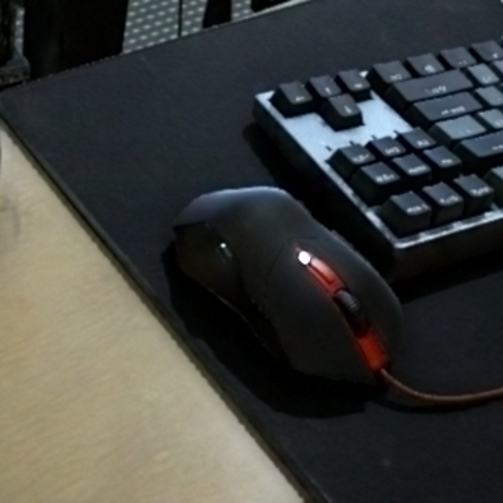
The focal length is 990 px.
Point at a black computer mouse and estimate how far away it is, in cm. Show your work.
Pixel: (307, 289)
Edge pixels: (202, 196), (383, 369)
Size in pixels = √((383 - 202)² + (369 - 196)²) = 250 px
Physical size ≈ 11.6 cm
Distance from the camera = focal length × physical size / size in pixels = 990 × 11.6 / 250 = 45.9 cm
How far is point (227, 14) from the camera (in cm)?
91.6
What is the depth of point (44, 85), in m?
0.546
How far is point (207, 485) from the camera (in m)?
0.386
